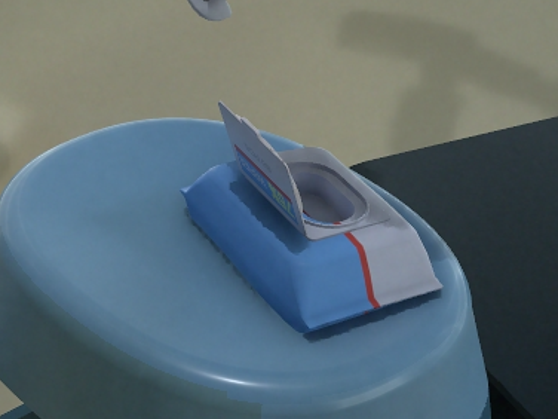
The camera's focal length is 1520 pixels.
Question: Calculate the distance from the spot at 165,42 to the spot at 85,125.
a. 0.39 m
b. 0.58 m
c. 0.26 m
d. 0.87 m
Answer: c

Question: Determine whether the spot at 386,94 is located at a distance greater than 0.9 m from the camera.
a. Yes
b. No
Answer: a

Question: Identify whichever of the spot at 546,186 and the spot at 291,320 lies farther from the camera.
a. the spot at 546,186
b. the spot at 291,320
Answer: a

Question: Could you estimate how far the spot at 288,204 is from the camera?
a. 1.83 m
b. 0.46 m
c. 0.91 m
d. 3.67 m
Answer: c

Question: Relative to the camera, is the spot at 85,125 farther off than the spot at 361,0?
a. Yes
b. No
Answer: b

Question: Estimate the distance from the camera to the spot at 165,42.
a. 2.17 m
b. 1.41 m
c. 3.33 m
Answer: a

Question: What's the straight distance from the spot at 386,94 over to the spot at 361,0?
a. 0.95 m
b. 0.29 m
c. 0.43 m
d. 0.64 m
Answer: b

